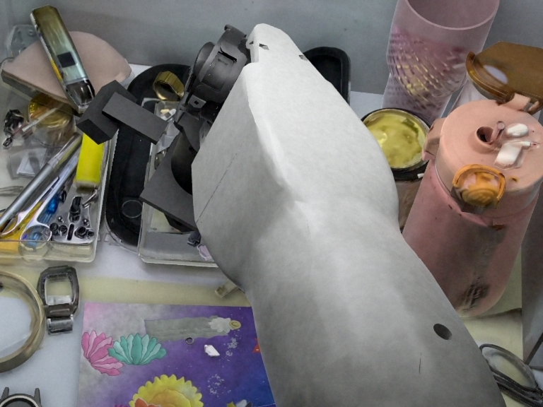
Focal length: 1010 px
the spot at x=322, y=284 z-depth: 49 centimeters.
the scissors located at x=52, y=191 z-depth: 90 centimeters.
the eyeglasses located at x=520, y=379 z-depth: 83 centimeters.
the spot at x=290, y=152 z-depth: 56 centimeters.
